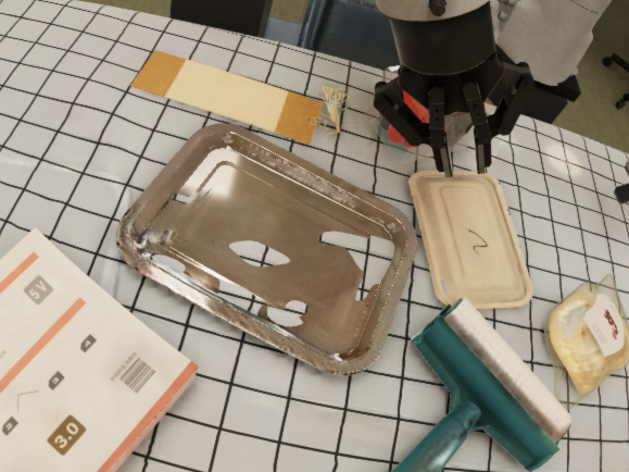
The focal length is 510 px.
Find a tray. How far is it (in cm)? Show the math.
Pixel: (285, 203)
Opposite edges: (151, 181), (396, 309)
Size in pixels = √((396 − 151)² + (309 − 181)²) = 276 px
True size ≈ 25.0 cm
Distance = focal length × true size / size in pixels = 510 × 25.0 / 276 = 46.2 cm
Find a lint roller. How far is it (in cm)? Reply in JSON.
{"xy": [492, 370], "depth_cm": 38.8}
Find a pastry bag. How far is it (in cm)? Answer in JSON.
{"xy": [571, 333], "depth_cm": 43.1}
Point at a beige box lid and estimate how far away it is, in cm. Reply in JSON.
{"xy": [454, 246], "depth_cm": 50.2}
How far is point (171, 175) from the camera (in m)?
0.464
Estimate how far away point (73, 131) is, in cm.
48.7
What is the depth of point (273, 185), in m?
0.502
